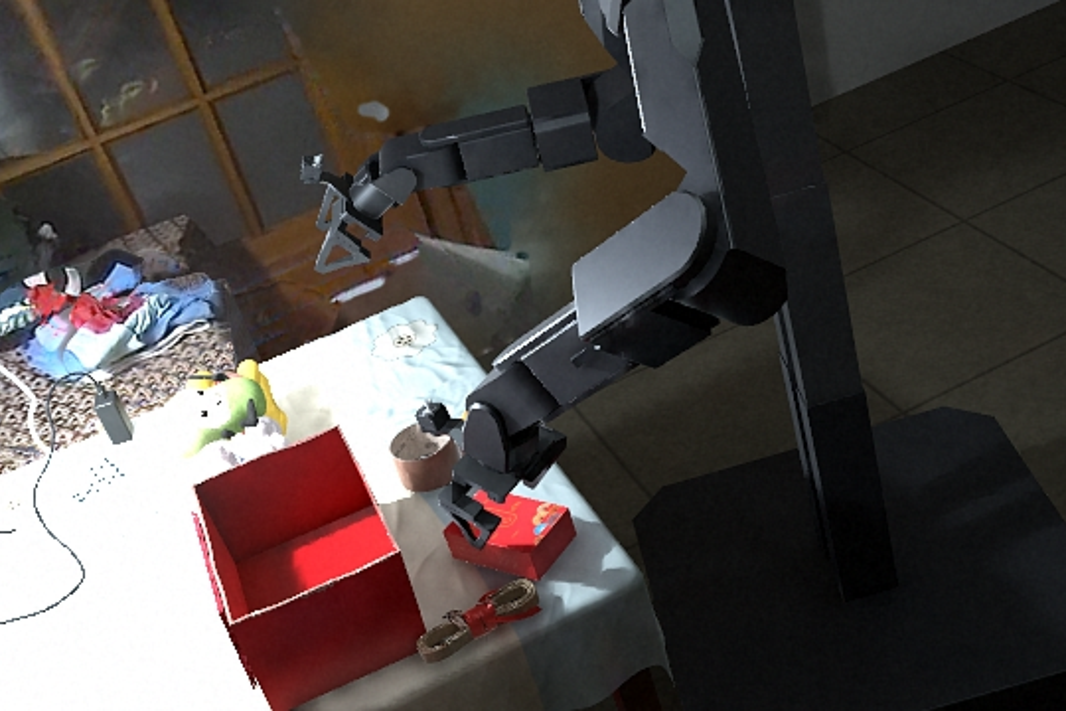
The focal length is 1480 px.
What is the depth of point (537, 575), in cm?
156.3
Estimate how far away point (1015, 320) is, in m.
2.985
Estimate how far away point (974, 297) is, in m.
3.088
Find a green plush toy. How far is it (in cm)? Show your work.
Location: (212, 409)
Edges: (159, 433), (257, 383)
Size in the image = √((257 - 159)² + (433 - 383)²) = 110 px
Actual size ≈ 13.1 cm
Depth = focal length × actual size / size in the image = 1480 × 13.1 / 110 = 176.3 cm
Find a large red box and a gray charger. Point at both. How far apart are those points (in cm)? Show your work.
Large red box: at (291, 577), depth ≈ 166.7 cm
Gray charger: at (119, 421), depth ≈ 191.7 cm
Offset in the image plane ≈ 32.1 cm
Depth offset = 191.7 - 166.7 = 25.0 cm
Total distance = √(offset in the image plane² + depth offset²) = √(32.1² + 25.0²) = 40.7 cm
